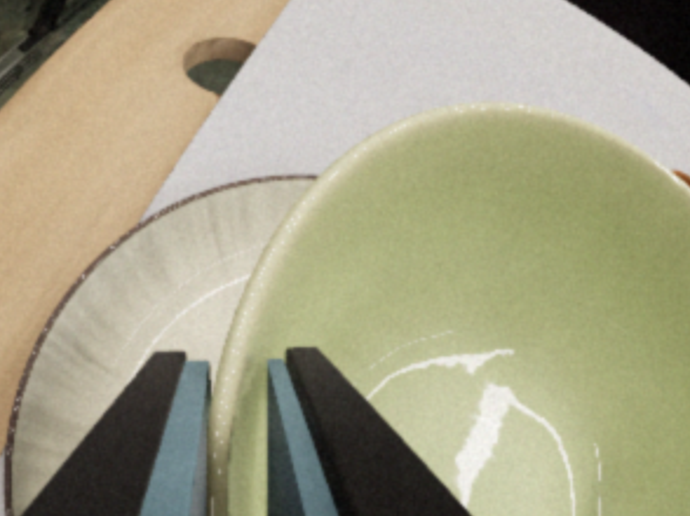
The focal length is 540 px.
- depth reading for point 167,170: 0.221m
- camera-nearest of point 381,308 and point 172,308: Point 381,308
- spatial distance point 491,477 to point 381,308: 0.047m
